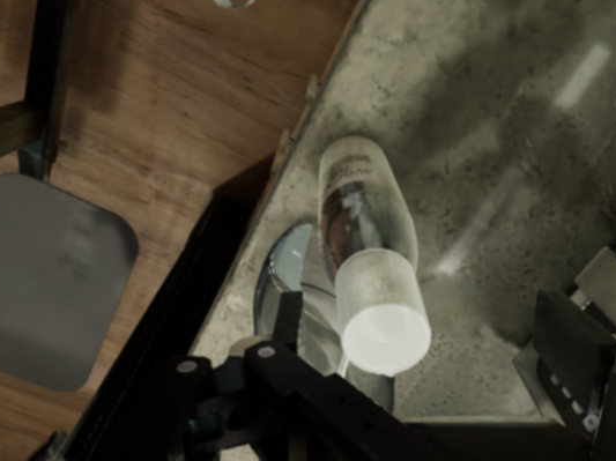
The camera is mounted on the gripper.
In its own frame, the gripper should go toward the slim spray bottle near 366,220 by 13 millimetres left and 18 millimetres up.
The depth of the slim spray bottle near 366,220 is 215 millimetres.
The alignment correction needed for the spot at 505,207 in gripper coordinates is 113 millimetres right and 12 millimetres down.
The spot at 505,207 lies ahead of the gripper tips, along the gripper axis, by 211 millimetres.
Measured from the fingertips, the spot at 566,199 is 264 millimetres away.
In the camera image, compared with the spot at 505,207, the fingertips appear lower.
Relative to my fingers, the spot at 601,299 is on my right.
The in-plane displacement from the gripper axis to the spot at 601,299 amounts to 143 millimetres right and 50 millimetres down.
